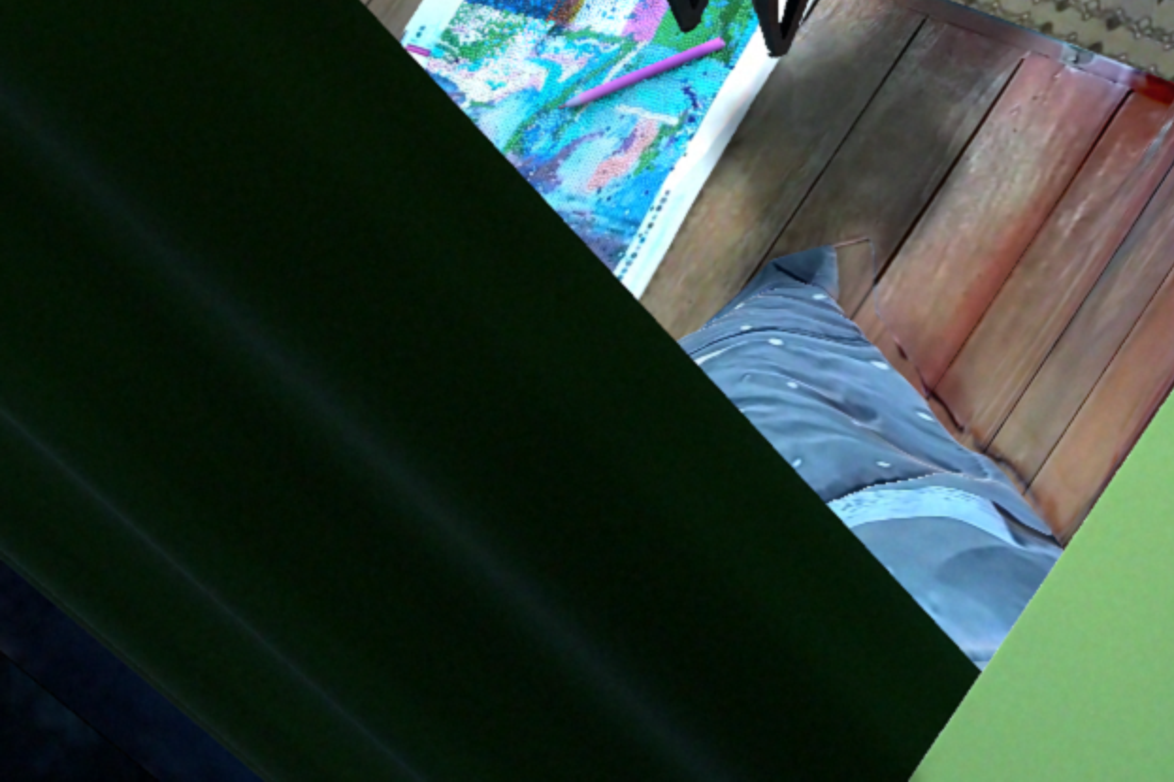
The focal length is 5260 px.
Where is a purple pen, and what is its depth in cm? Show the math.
Pixel: (613, 83)
Edges: (557, 108), (723, 41)
Size in pixels = √((723 − 557)² + (108 − 41)²) = 179 px
Actual size ≈ 11.8 cm
Distance from the camera = focal length × actual size ÷ size in pixels = 5260 × 11.8 ÷ 179 = 346.7 cm
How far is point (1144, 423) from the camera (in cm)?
284.7
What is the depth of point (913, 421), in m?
3.017
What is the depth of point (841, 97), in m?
3.226
